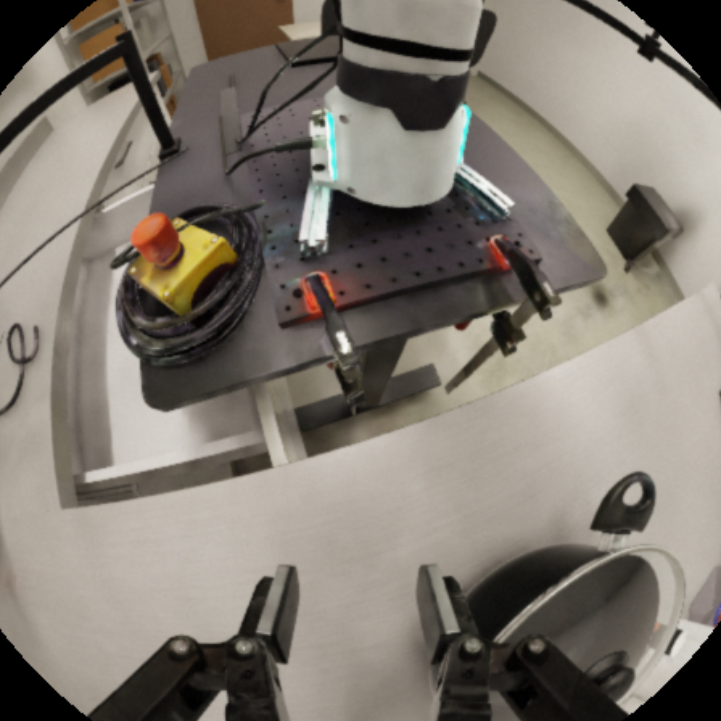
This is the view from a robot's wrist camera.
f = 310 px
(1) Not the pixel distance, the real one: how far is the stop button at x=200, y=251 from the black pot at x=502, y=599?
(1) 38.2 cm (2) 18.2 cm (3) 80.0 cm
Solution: 1
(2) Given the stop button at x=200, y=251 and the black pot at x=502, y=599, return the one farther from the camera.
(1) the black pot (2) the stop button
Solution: 2
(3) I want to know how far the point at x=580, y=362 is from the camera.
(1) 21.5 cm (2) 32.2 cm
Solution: 2
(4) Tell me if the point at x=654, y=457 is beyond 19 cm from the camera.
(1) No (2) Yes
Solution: 2
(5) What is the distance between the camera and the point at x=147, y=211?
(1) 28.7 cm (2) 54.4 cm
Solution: 2
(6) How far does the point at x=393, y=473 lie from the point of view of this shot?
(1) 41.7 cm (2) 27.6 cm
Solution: 2
